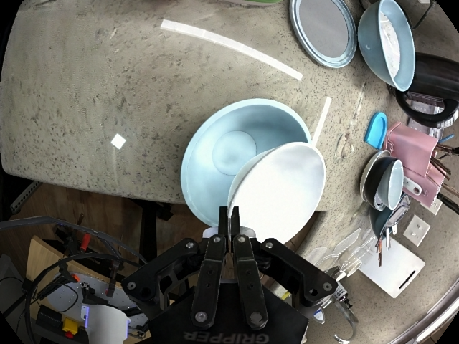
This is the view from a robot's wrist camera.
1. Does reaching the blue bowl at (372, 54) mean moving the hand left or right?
The blue bowl at (372, 54)? right.
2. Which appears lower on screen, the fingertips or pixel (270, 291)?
Pixel (270, 291) is lower in the image.
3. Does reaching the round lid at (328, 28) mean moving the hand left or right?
The round lid at (328, 28)? right.
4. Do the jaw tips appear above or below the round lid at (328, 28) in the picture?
The jaw tips appear below the round lid at (328, 28) in the picture.
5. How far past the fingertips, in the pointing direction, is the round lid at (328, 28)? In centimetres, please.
20.6 centimetres from the fingertips.
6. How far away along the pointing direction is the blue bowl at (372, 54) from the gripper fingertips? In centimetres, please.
17.1 centimetres forward.
